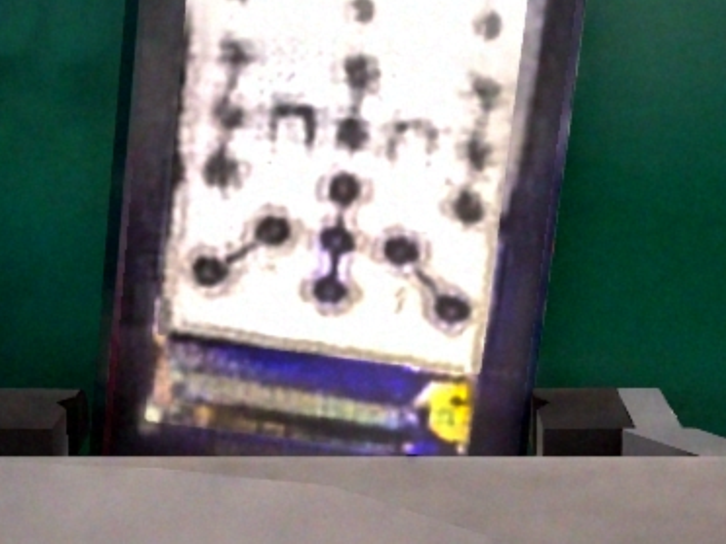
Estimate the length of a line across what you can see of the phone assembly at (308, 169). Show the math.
True span ≈ 5.0 cm
Opposite edges: (113, 154), (561, 190)
Span in the image = √((561 − 113)² + (190 − 154)²) = 449 px
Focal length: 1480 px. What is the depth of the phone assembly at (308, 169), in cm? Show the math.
Distance = focal length × true span / span in the image = 1480 × 5.0 / 449 = 16.5 cm
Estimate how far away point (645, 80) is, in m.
0.20
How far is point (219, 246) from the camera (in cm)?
16.3
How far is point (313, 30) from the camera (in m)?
0.16
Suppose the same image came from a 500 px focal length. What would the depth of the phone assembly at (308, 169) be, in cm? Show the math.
Distance = focal length × true span / span in the image = 500 × 5.0 / 449 = 5.6 cm
